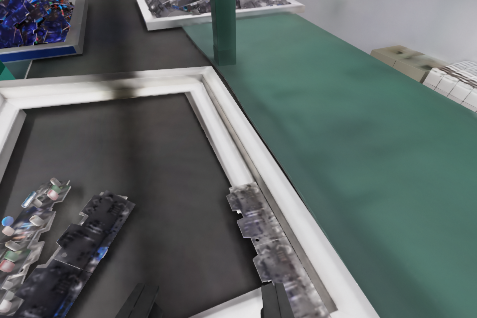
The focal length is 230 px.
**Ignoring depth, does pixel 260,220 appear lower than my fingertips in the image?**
No.

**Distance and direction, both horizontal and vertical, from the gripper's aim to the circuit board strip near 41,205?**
Shift 19.5 centimetres to the left and 0.1 centimetres up.

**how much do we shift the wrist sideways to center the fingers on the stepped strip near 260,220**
Probably 3.7 centimetres to the right.

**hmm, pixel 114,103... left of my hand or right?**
Should be left.

